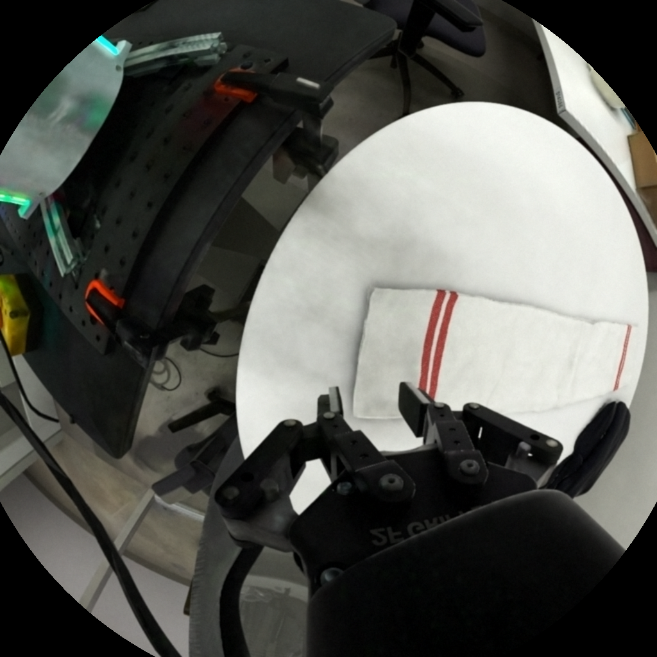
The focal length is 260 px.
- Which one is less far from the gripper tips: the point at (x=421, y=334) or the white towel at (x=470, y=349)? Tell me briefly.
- the point at (x=421, y=334)
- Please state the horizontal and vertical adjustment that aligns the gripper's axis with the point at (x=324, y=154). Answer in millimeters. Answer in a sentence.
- The gripper should go 28mm to the left and 193mm up.
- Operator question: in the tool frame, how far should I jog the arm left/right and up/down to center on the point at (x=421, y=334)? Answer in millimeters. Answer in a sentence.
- The in-plane displacement from the gripper axis to the point at (x=421, y=334) amounts to 68mm to the right and 26mm up.
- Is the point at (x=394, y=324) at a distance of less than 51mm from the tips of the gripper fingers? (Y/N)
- N
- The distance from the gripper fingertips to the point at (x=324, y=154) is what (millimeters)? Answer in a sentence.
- I estimate 205mm.
